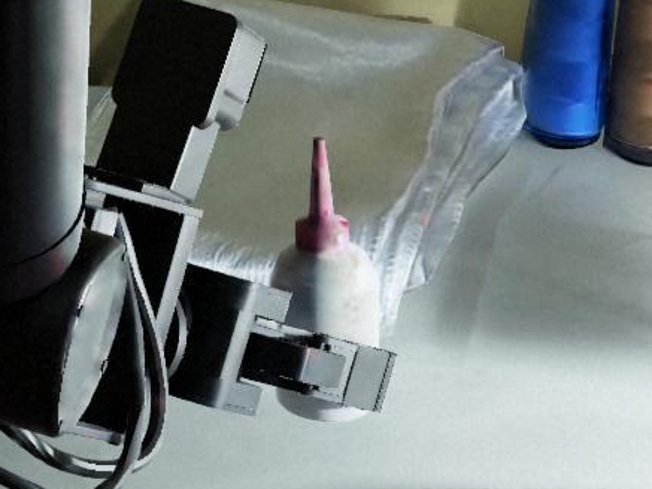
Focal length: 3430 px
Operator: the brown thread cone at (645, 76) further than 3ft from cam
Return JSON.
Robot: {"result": true}
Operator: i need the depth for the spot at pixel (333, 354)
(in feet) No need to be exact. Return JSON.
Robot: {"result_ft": 5}
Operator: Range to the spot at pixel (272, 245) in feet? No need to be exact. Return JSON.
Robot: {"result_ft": 6}
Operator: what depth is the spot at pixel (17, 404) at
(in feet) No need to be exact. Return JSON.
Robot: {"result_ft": 4}
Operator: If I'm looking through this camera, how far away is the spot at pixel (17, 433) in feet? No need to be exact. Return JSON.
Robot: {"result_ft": 4}
